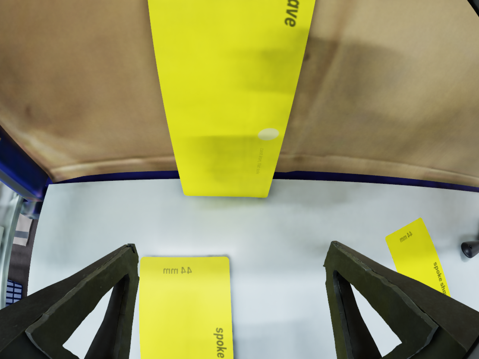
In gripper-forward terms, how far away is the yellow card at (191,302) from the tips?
1.0 inches.
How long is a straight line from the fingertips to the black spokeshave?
14.1 inches.
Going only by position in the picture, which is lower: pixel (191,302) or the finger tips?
Pixel (191,302).
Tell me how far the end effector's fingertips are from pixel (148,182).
5.6 inches.
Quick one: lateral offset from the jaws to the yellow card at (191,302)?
Left by 1.2 inches.
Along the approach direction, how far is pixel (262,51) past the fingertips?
1.9 inches.
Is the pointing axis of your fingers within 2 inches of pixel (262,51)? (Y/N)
N.
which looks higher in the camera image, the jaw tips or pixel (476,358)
The jaw tips.
